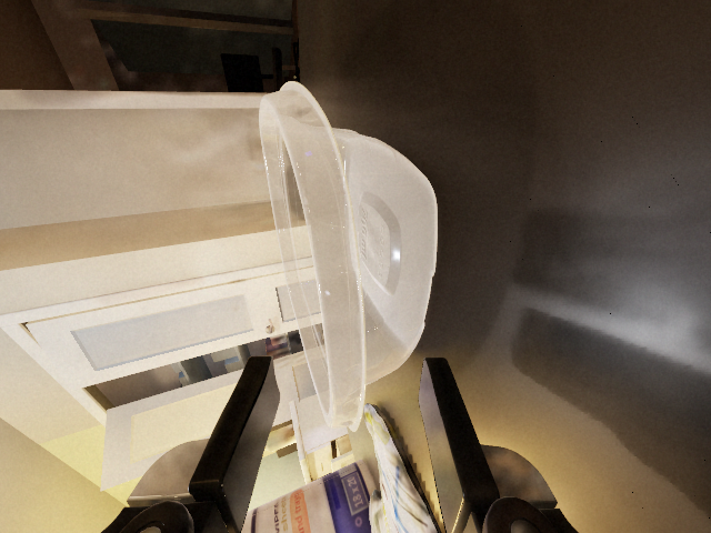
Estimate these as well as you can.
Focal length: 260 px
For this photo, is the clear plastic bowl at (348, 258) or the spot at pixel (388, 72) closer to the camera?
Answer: the clear plastic bowl at (348, 258)
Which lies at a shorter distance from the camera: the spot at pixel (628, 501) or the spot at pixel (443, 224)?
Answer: the spot at pixel (628, 501)
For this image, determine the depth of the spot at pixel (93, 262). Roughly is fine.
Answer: It's 128 centimetres away.
